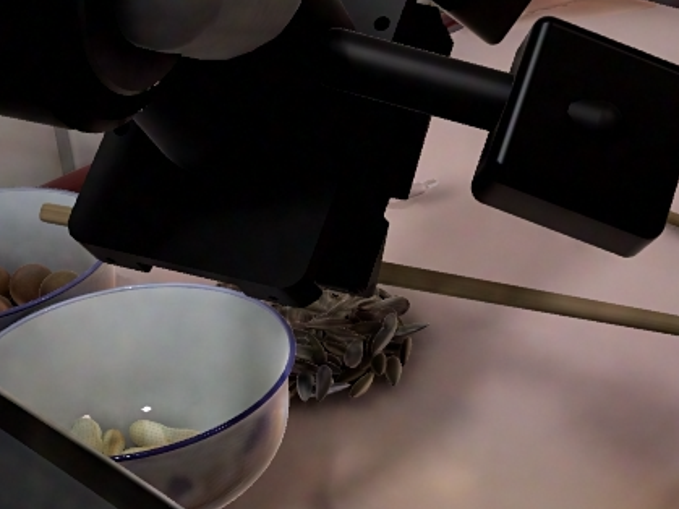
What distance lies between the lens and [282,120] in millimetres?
379

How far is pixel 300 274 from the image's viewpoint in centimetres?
38.3

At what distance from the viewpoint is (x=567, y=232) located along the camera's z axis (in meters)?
0.373

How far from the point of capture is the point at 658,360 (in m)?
0.769

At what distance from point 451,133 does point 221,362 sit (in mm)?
325

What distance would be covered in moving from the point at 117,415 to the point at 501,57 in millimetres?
470

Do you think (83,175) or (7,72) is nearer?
(7,72)

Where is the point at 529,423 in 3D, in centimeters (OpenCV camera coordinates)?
(8.4, 7.5, 73.5)

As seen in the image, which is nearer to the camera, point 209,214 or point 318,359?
point 209,214

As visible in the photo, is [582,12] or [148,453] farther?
[582,12]

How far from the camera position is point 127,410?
0.742 metres

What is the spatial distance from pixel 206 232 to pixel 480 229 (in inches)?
20.32

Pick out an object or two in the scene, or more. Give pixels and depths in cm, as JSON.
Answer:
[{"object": "wooden chopstick", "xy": [511, 297], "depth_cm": 49.1}]

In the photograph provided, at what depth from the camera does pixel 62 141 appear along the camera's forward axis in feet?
3.255

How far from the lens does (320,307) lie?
812 mm

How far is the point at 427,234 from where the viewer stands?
2.955ft

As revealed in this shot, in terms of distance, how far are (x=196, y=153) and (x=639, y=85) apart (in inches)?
4.04

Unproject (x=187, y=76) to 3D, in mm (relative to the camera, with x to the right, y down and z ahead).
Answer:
(-33, -38, 358)
